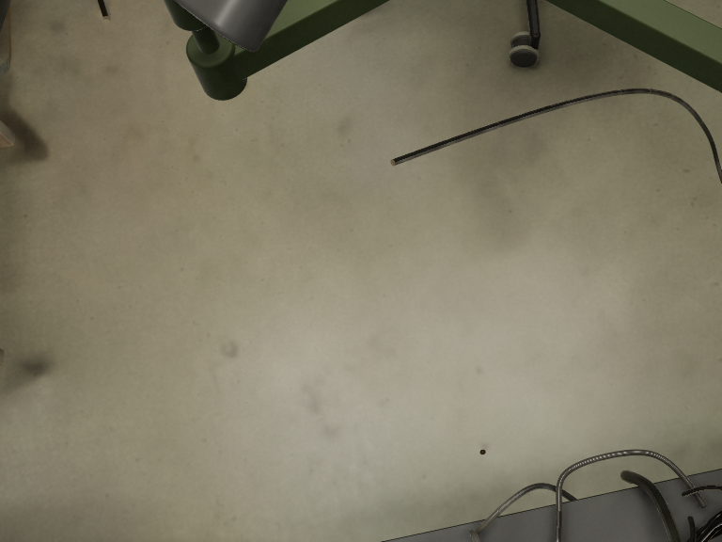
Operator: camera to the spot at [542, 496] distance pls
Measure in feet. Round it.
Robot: 5 ft
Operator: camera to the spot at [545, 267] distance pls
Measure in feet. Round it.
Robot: 5 ft
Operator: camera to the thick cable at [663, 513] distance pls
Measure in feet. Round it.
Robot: 2 ft
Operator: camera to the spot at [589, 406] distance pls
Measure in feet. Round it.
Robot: 5 ft
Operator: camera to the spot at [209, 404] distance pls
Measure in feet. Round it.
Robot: 5 ft
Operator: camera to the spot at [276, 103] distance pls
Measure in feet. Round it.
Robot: 6 ft
